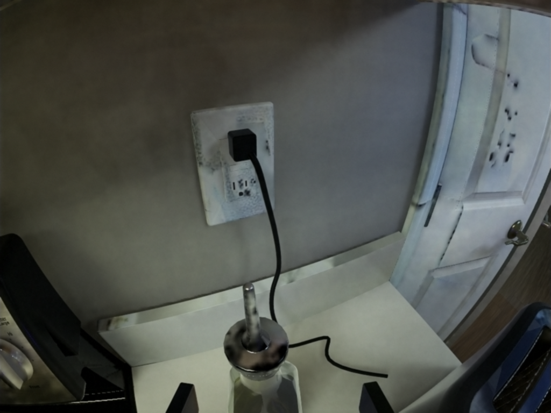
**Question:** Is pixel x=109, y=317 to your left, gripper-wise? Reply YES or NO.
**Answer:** YES.

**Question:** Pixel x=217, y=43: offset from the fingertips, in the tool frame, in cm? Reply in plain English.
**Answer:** The TCP reaches pixel x=217, y=43 after a tool-frame translation of 5.1 cm left, 23.8 cm up and 6.4 cm forward.

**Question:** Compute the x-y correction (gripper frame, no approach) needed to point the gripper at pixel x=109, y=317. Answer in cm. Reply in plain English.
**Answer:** To center pixel x=109, y=317 on the tool axis, the gripper moves 23.1 cm left and 5.1 cm down.

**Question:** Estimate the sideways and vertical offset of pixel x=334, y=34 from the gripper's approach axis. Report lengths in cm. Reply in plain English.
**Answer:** Aligning the claw with pixel x=334, y=34 in the gripper's frame takes 5.7 cm right and 27.3 cm up.

